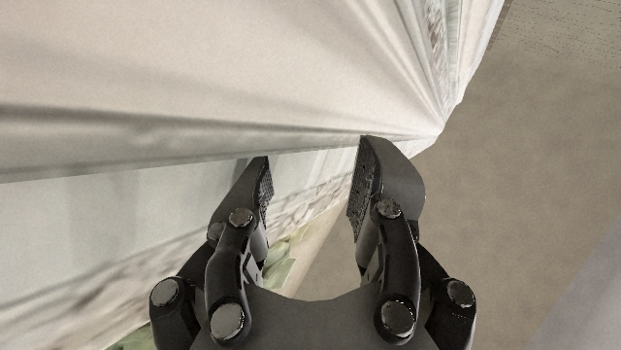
The lateral shift required before the jaws line up with the surface at (x=310, y=136) is 0.1 cm left.
The lateral shift required before the jaws line up with the surface at (x=465, y=12) is 21.5 cm right.
The lateral shift required before the jaws line up with the surface at (x=407, y=69) is 8.7 cm right.
